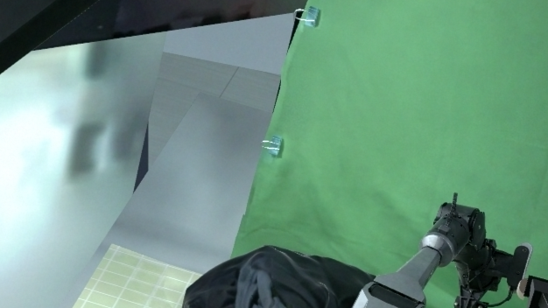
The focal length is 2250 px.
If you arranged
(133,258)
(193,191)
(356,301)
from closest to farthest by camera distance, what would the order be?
1. (356,301)
2. (133,258)
3. (193,191)

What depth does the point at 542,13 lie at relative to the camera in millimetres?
3679

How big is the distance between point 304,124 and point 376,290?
0.573m

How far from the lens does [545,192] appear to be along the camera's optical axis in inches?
149.78

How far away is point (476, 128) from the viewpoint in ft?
12.412

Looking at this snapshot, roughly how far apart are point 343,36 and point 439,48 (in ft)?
0.532

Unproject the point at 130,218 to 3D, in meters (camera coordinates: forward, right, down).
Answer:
(4.106, -0.261, 0.117)

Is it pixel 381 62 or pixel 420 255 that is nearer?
pixel 420 255

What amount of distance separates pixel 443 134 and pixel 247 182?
0.639m

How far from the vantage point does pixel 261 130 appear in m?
4.554

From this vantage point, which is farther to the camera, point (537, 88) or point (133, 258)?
point (133, 258)

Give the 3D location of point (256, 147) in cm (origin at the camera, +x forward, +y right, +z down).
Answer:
(448.1, -3.6, -1.3)

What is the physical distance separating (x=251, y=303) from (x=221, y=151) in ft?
2.407

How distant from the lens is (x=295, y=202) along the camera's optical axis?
3905 millimetres

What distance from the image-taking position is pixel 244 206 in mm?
4243

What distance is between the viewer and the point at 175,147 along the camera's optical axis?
440.4cm

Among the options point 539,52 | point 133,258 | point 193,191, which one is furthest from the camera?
point 193,191

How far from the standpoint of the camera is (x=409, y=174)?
384.2 cm

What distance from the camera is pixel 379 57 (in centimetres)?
376.7

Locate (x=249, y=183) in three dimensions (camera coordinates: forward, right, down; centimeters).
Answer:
(433.5, -4.6, 5.6)

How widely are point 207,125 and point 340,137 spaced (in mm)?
725

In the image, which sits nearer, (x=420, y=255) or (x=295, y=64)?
(x=420, y=255)

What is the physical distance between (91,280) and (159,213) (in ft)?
1.024
